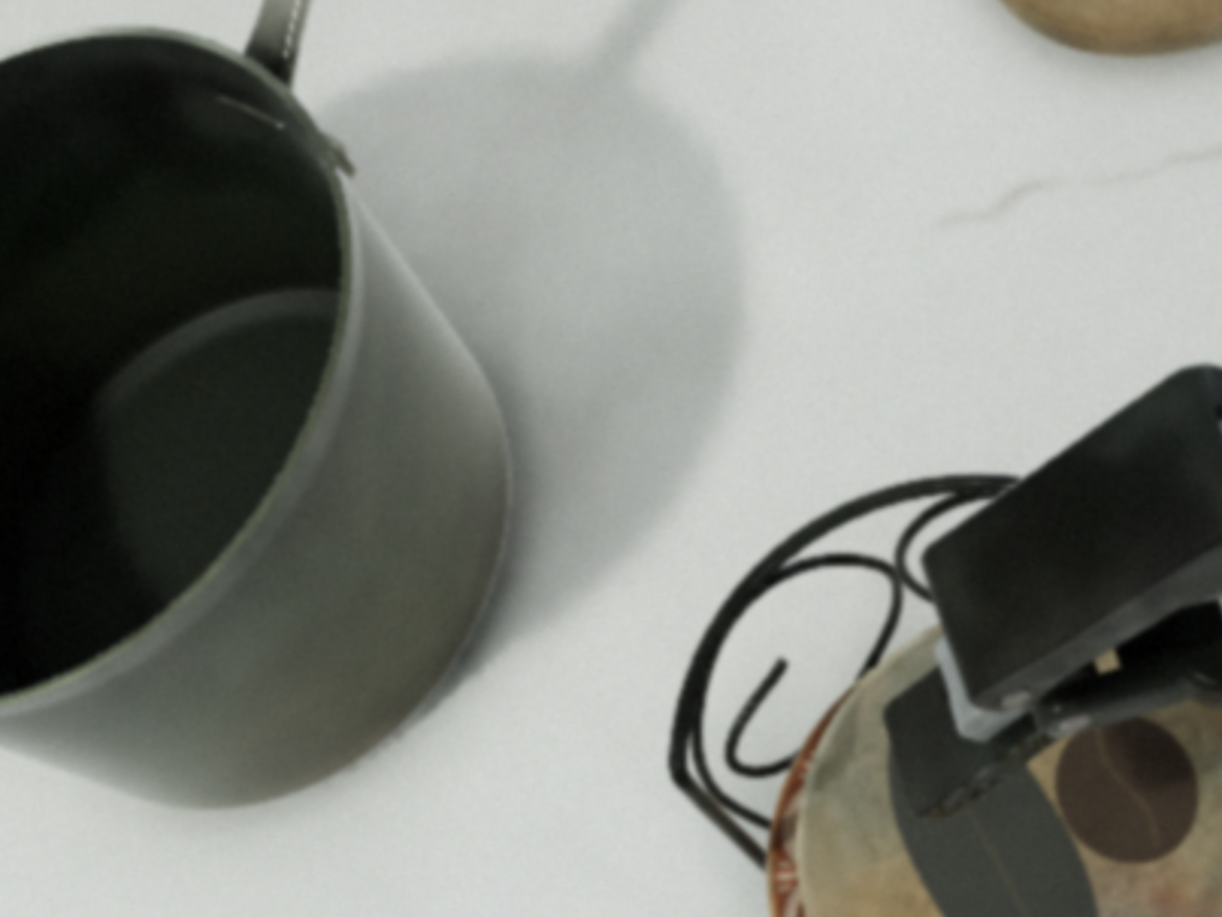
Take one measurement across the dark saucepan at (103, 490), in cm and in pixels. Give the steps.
True size ≈ 18.5 cm
Endpoints: (9, 48), (172, 807)
Size in the image = √((172 − 9)² + (807 − 48)²) = 776 px
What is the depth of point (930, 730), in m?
0.399
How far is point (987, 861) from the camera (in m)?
0.451
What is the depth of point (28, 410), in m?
0.624
